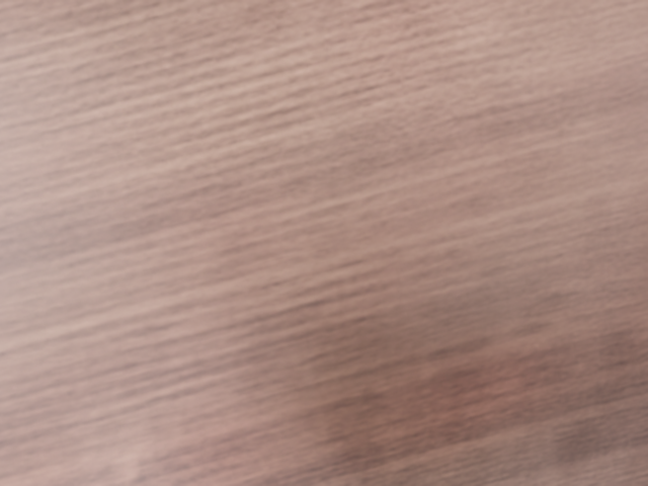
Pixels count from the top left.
Relative to the camera, point (448, 470) sits at a depth of 0.18 m.
Relative to the camera, point (360, 167) sits at a depth of 0.16 m.
Relative to the camera, point (77, 209) sits at a depth of 0.16 m.
Relative to the camera, point (613, 436) sits at a depth of 0.19 m.
Relative to the camera, point (181, 7) sits at a depth of 0.15 m.
Relative to the camera, point (478, 274) sits at a depth of 0.17 m.
The camera is separated from point (617, 69) by 0.17 m.
Measured point to point, point (613, 436) and point (181, 7) are 0.12 m apart.
